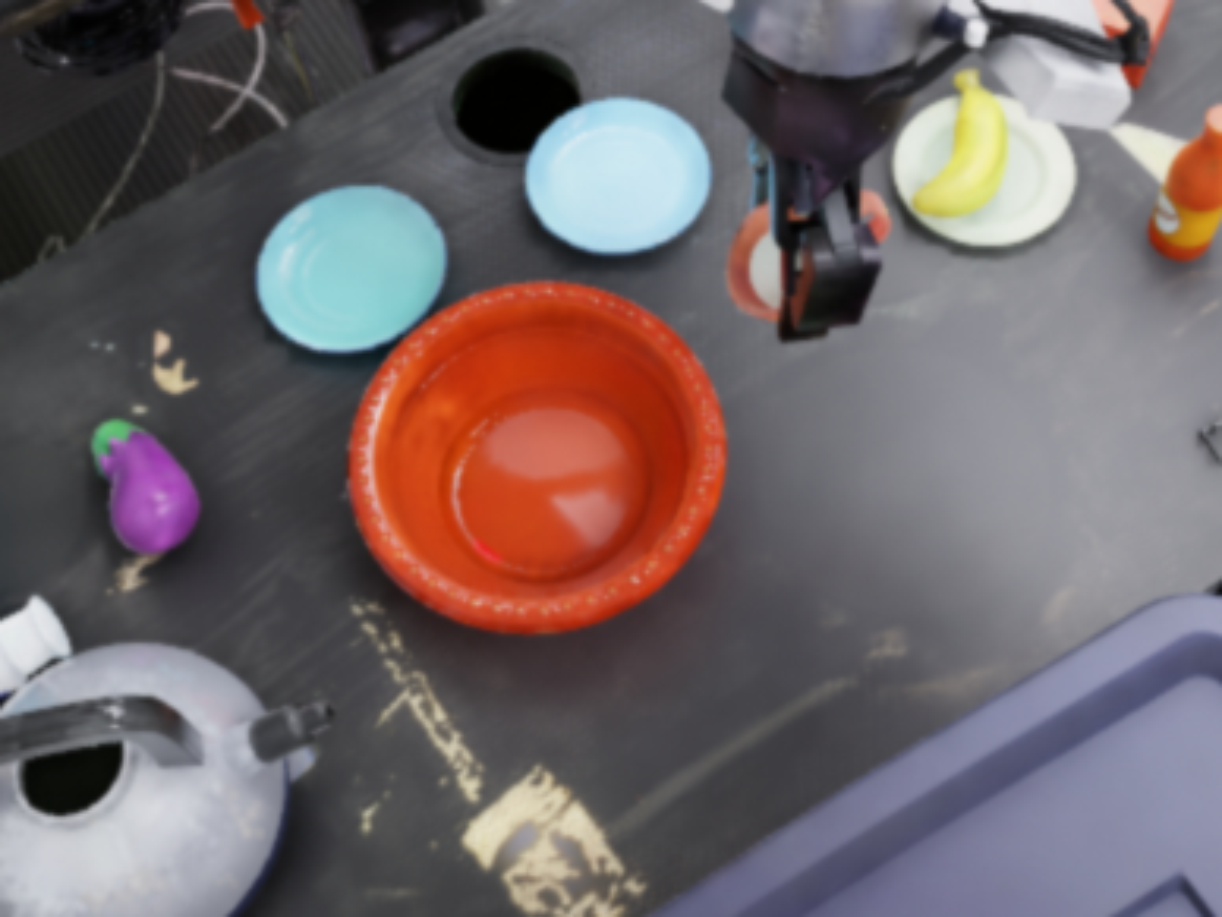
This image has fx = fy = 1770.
To grasp the turquoise plate at (388, 244), the gripper must open about 100 millimeters.
Width-wise, the red bowl comes in at 177 millimeters.
Measured from the camera, the red bowl is 876 millimeters away.
The distance separating the kettle at (111, 773) and the yellow banana at (974, 187) is roughly 505 millimeters.
Looking through the camera, the turquoise plate at (388, 244) is about 941 millimeters away.
The kettle has a depth from the camera of 803 millimeters.
Taking depth into account, the red bowl at (606, 467) and the turquoise plate at (388, 244) are 176 millimeters apart.
The yellow banana at (974, 187) appears at a camera distance of 919 millimeters.
